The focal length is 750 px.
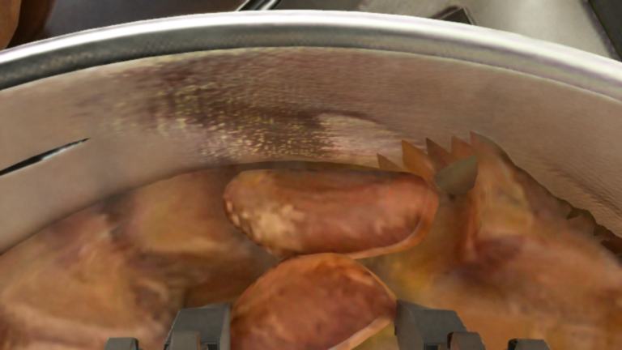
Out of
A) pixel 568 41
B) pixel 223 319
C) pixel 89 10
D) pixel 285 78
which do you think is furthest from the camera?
pixel 568 41

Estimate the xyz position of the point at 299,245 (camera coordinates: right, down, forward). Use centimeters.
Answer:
(-0.3, 2.0, 21.4)

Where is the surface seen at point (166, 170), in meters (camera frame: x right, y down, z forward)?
(-0.043, -0.001, 0.223)

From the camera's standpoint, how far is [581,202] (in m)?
0.205

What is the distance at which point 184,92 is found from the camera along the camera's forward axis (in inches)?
6.33

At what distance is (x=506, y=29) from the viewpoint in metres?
0.292

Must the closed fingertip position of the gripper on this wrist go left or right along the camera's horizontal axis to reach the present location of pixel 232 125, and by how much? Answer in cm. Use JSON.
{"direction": "left", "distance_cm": 2.0}

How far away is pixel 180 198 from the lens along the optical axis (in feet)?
0.725

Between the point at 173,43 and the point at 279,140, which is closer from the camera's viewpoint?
the point at 173,43

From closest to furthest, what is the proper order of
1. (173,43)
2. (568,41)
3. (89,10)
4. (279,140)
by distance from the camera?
(173,43) → (279,140) → (89,10) → (568,41)

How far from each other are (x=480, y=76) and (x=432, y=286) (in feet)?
0.333

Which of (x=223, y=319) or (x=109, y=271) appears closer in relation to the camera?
(x=223, y=319)

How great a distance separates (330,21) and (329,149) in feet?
0.282

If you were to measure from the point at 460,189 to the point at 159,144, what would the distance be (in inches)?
3.66

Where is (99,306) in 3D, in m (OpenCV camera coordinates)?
(-0.059, 0.037, 0.208)

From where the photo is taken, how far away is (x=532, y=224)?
215 mm

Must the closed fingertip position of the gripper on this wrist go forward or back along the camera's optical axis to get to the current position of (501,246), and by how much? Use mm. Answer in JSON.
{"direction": "back", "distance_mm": 21}

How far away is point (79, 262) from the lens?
21.6 centimetres

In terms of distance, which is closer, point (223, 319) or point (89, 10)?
point (223, 319)

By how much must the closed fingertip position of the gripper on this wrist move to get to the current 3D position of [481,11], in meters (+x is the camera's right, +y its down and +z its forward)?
(0.066, -0.105, 0.058)

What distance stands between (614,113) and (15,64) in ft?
0.369

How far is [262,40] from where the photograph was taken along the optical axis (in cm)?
13.6

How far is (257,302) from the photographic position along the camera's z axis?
207 mm

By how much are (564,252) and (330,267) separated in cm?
6.7

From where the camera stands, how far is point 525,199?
214 millimetres

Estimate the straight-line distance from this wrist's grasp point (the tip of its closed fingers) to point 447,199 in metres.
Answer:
0.055

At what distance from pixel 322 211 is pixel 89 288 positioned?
6.9cm
